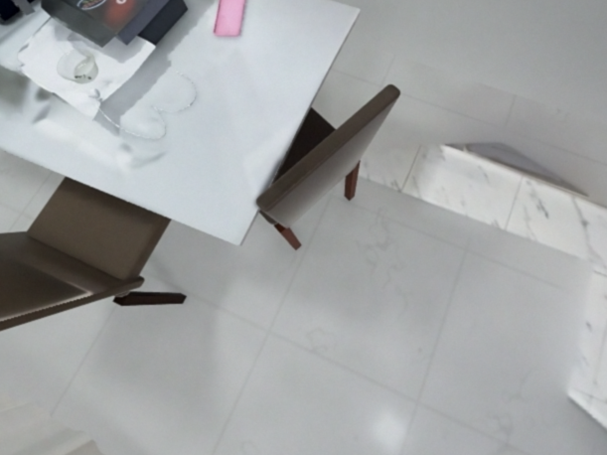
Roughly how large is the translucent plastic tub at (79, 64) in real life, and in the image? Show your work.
Physical span ~ 10.1 cm
Edge pixels: (56, 66), (97, 66)
Apparent span = 97 - 56 = 41 px
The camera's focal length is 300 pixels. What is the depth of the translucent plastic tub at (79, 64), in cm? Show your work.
Distance from the camera = focal length * physical span / apparent span = 300 * 10.1 / 41 = 73.9 cm
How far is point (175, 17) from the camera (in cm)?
88.9
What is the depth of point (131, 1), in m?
0.784
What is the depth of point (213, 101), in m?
0.824
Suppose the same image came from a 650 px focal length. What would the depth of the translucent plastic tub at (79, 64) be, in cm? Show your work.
Distance from the camera = focal length * physical span / apparent span = 650 * 10.1 / 41 = 160.1 cm
